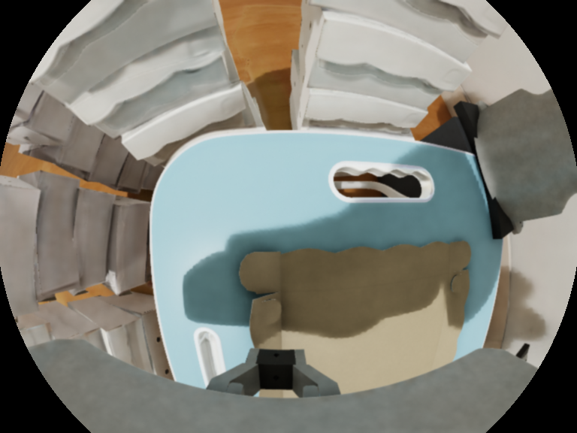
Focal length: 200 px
### whats the distance gripper tips -> the stacked box at x=90, y=241
I need it in cm.
26.9 centimetres

### how far do the fingers have to go forward to get to point x=354, y=149
I need it in cm.
4.5 centimetres

### Quick one: fingertip distance to point x=465, y=166, in cm?
24.9 centimetres

